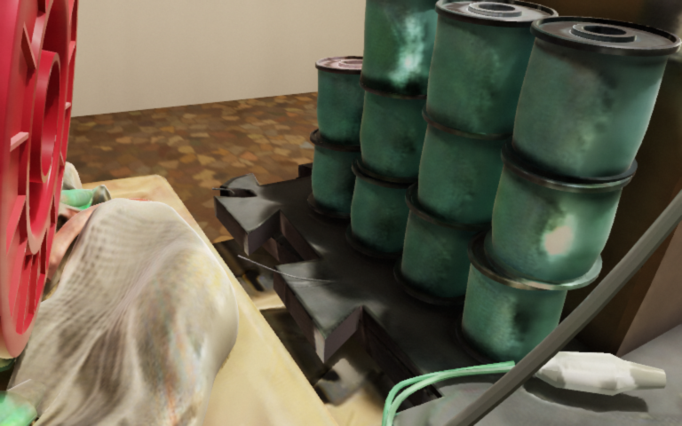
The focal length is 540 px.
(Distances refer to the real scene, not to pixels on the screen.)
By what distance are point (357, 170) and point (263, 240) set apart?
11.1 centimetres

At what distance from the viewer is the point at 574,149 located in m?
0.244

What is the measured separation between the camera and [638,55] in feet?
0.717

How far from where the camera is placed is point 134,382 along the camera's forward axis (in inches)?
8.78

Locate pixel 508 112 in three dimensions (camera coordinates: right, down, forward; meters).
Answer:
(0.089, -0.053, 0.286)

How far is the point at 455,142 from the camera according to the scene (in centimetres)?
30.3

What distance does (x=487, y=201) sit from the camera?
31.7cm

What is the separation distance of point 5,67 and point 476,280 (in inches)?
9.71

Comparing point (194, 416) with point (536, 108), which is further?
point (536, 108)

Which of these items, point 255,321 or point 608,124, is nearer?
point 608,124

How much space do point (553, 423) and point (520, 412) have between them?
0.017 meters

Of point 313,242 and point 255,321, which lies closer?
point 255,321

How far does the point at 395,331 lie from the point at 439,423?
0.223 feet

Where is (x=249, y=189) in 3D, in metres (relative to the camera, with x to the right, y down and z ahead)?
(-0.087, -0.022, 0.514)

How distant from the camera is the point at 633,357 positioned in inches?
13.05

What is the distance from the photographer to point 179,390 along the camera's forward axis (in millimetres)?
221

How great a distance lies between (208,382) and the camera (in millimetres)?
236

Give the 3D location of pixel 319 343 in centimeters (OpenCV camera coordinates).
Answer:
(-1.4, 8.2, 33.9)

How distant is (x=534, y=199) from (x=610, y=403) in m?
0.129

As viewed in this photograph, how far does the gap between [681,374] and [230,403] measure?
0.262 metres

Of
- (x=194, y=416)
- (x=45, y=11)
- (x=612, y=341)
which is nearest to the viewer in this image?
(x=45, y=11)

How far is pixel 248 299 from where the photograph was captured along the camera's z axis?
0.996 ft

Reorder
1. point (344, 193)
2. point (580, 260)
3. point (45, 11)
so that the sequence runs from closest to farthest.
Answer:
point (45, 11)
point (580, 260)
point (344, 193)
